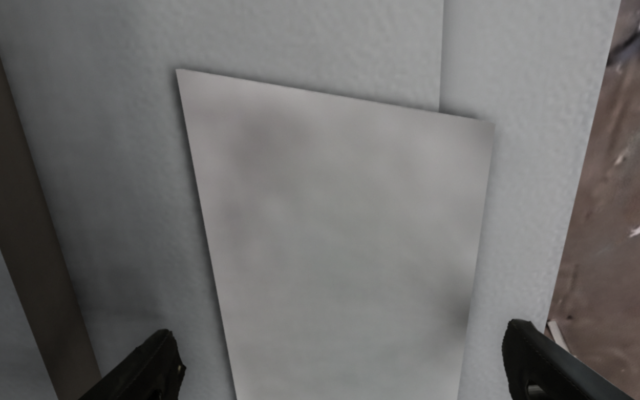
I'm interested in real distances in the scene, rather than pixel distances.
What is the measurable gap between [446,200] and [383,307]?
0.036 meters

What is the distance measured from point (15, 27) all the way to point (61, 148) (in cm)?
2.8

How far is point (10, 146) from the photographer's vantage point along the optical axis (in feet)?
0.279

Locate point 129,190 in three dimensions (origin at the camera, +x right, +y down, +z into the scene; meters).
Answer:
(-0.051, -0.002, 0.094)

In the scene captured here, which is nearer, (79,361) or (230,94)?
(230,94)

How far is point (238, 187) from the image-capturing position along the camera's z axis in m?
0.089

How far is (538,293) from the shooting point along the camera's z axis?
10.9 centimetres

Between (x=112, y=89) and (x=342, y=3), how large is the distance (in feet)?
0.191

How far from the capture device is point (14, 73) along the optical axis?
0.084 metres

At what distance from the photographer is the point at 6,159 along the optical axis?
8.4 centimetres

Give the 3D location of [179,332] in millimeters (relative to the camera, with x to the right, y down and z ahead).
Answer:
(-44, 42, 111)

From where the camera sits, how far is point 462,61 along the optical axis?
0.280ft

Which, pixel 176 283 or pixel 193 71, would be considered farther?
pixel 176 283

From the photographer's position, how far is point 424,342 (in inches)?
4.22

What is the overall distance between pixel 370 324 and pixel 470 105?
0.067m

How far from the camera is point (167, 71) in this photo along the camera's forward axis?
0.084 metres

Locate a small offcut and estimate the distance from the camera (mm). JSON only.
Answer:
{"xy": [361, 231], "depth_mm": 94}
